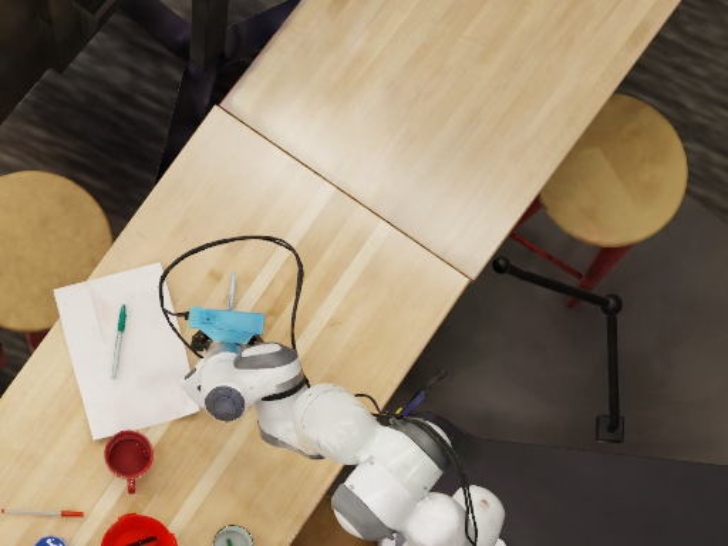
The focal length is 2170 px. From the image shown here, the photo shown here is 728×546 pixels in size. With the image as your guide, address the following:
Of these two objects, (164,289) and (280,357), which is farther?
(164,289)

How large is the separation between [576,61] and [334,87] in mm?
480

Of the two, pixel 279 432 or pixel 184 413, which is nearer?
pixel 279 432

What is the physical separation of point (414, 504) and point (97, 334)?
2.857 feet

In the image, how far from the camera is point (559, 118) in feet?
13.855

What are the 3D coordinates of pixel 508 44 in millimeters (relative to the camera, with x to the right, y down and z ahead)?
(282, -447, 4241)

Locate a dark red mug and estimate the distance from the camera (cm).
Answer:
(131, 465), 400.0 cm

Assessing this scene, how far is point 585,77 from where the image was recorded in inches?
167.12

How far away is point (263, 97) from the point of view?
4169 millimetres

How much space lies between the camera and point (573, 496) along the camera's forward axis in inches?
162.35

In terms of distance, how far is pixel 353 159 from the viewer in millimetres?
4163

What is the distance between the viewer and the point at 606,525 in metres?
4.120

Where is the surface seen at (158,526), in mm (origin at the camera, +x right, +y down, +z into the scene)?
(-374, 462, 3944)

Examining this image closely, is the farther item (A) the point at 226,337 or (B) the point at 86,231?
(B) the point at 86,231

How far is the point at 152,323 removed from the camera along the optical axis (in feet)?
13.311

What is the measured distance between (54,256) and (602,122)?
117.6 centimetres

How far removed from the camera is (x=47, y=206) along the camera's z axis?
4.413 meters

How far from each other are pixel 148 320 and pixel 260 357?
1.334 feet
